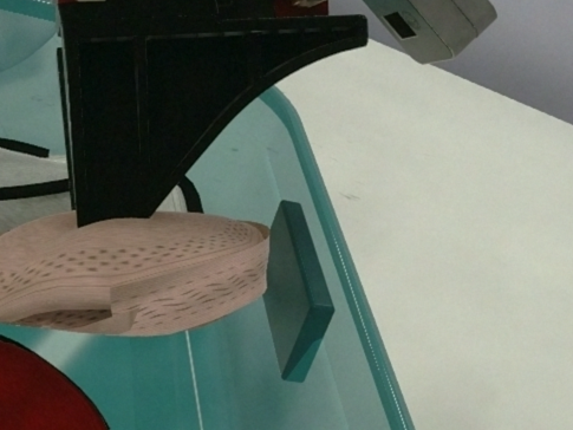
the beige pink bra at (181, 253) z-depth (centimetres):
33
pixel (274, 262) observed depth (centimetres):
43
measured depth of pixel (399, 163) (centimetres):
70
